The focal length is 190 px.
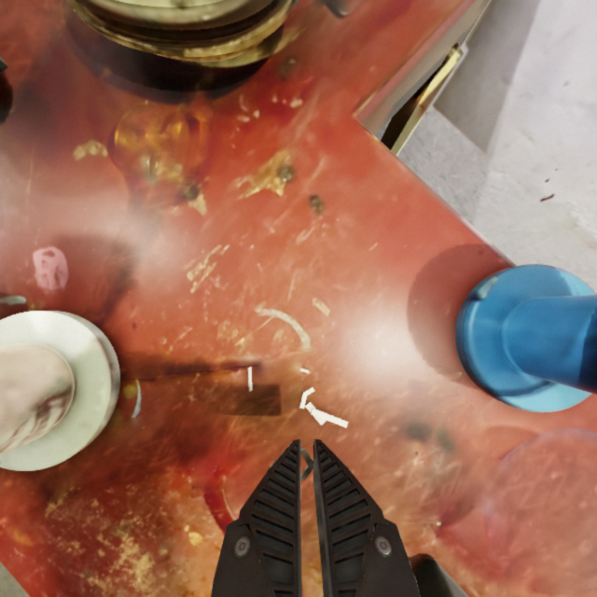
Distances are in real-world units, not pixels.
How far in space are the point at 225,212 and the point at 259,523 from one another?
21.3cm

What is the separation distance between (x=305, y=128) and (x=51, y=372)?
306mm

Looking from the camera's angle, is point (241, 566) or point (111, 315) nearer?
point (241, 566)

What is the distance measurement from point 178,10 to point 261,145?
3.48 inches

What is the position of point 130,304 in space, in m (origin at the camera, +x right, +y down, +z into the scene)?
(-0.158, 0.006, 0.182)

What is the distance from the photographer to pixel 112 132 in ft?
0.627

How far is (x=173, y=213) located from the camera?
0.187 meters

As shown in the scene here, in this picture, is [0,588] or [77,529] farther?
[0,588]

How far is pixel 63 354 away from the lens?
0.166m

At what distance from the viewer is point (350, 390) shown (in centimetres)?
17.9

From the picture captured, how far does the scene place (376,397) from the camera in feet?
0.588

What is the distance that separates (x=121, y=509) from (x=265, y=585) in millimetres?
205

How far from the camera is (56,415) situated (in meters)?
0.153

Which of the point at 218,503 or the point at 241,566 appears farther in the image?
the point at 218,503

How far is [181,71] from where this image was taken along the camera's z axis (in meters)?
0.196

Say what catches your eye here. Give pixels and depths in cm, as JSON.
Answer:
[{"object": "blue plastic spool", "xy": [540, 330], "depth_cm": 14.5}]

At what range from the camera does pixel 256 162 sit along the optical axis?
191 millimetres

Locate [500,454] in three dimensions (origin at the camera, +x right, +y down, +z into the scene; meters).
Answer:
(0.185, 0.143, 0.177)
